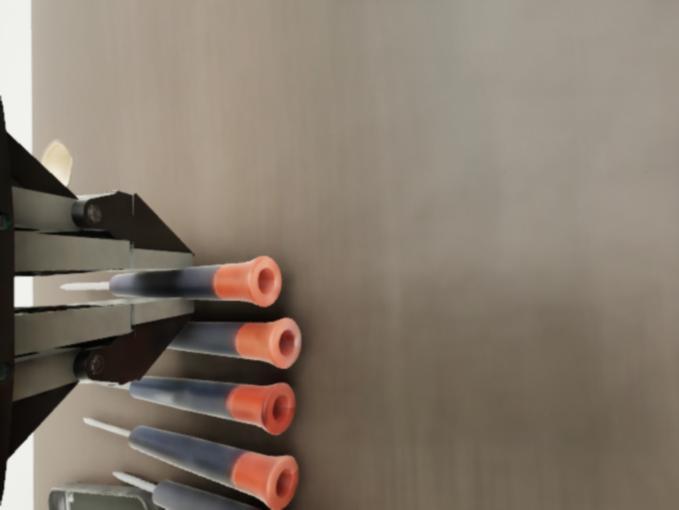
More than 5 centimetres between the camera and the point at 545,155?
Yes.
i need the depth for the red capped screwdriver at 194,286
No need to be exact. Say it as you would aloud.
Fourteen centimetres.
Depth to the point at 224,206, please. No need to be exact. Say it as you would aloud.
Sixteen centimetres.
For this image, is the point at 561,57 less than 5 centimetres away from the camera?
No.
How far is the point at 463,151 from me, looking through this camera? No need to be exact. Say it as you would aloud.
Twelve centimetres.
